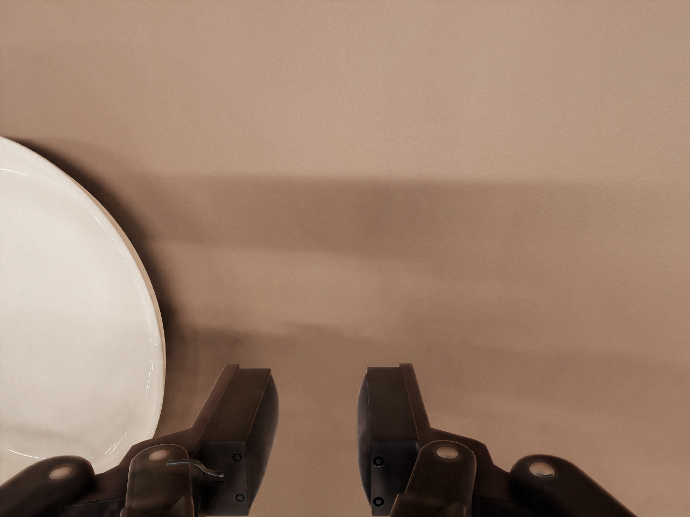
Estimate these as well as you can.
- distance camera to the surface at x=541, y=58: 20.2 centimeters.
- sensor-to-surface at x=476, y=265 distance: 22.5 centimeters.
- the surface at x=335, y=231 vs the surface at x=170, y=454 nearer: The surface at x=170, y=454.
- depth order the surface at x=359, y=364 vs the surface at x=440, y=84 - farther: The surface at x=359, y=364.
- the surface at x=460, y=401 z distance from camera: 24.1 centimeters.
